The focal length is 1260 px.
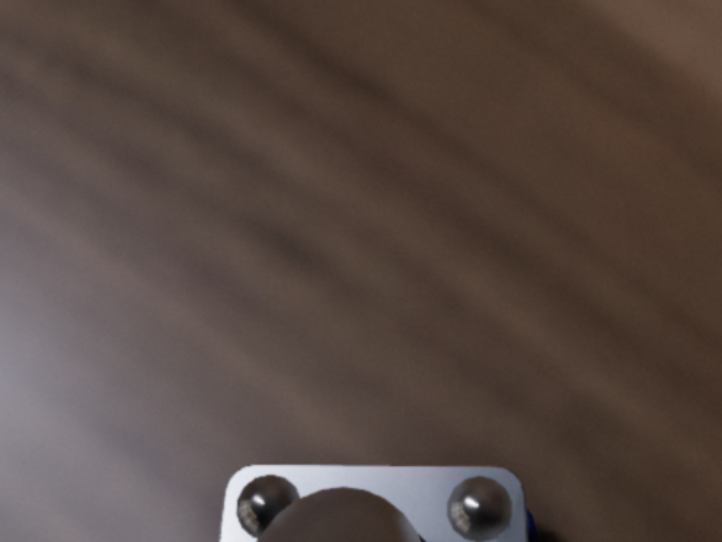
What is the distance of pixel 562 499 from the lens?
12.5cm

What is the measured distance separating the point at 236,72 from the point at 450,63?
0.93 inches

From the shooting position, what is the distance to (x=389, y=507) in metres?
0.07

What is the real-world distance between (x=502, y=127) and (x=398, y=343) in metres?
0.03

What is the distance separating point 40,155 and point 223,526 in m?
0.07

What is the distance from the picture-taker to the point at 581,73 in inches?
5.47

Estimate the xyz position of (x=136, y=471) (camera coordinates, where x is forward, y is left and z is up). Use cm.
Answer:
(13.0, 2.3, -2.0)

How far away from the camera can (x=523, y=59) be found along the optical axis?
0.459ft

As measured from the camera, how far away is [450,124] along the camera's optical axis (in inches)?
5.45

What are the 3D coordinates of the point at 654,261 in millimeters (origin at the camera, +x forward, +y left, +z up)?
(132, -31, 1)

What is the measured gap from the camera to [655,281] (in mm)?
131

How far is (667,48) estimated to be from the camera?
0.14 metres

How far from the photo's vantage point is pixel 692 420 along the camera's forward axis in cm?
12.6

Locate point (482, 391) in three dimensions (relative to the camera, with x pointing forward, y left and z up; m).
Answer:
(0.129, -0.013, -0.012)

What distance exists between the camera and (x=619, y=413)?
127mm
